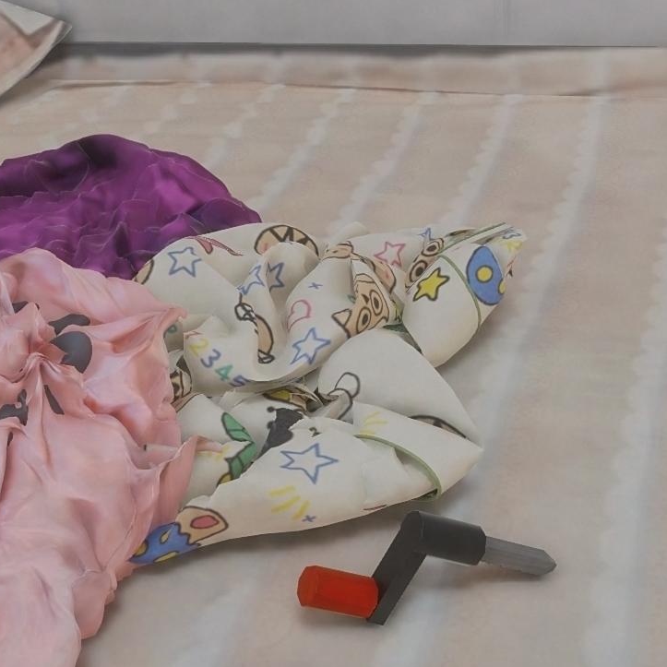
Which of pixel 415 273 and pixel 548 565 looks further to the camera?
pixel 415 273

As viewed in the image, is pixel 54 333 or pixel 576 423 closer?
pixel 54 333

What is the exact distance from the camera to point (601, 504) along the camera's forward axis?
0.485 m

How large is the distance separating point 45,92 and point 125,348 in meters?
0.662

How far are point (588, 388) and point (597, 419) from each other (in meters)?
0.028

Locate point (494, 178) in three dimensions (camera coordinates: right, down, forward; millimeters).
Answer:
(126, -121, 825)

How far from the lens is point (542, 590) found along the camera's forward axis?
1.447ft

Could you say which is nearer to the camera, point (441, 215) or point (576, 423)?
point (576, 423)

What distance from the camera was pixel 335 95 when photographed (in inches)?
39.65

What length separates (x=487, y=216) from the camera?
2.517 feet

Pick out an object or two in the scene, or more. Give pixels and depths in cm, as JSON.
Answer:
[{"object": "white cartoon print garment", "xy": [320, 363], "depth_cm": 52.7}, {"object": "crank", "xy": [327, 584], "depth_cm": 41.2}]

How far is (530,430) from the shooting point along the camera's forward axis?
0.537m

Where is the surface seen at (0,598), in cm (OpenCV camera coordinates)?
(-12.4, 9.9, 39.0)

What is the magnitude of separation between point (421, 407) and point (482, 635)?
0.362 ft

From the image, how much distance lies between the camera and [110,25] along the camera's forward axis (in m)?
1.096

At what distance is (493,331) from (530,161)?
26.9 centimetres

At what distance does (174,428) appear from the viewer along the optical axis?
0.478m

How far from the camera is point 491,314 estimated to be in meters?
0.642
